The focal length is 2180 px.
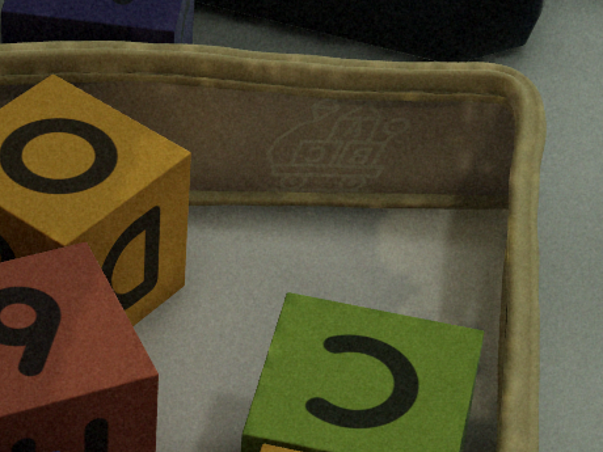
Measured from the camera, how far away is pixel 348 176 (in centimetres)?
62.9

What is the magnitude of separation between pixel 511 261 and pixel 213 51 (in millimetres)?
112

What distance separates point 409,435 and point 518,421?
2.8 cm

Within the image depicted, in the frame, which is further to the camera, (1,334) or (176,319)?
(176,319)

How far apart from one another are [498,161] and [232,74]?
8.1 centimetres

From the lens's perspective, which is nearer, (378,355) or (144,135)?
(378,355)

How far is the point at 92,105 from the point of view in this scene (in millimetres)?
582

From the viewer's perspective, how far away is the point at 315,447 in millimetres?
496

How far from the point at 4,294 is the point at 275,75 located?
0.392ft

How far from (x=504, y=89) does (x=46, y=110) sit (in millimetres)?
129

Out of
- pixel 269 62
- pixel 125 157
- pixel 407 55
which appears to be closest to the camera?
pixel 125 157

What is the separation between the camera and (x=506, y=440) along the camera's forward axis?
0.506 meters

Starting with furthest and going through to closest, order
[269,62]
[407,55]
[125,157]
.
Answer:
[407,55]
[269,62]
[125,157]

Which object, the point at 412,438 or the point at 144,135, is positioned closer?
the point at 412,438

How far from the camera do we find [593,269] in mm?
623

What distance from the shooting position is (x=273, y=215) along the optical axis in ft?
2.057

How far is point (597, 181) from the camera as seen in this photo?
652 millimetres

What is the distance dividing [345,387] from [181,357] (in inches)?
3.25

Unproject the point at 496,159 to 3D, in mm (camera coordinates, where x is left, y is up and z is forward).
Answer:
(-56, 19, 624)

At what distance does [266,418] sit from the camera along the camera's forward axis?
0.502 meters

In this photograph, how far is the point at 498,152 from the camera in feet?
2.042

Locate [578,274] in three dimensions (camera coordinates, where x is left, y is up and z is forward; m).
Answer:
(-0.079, -0.014, 0.621)

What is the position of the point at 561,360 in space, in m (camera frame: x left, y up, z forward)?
(-0.071, -0.037, 0.594)
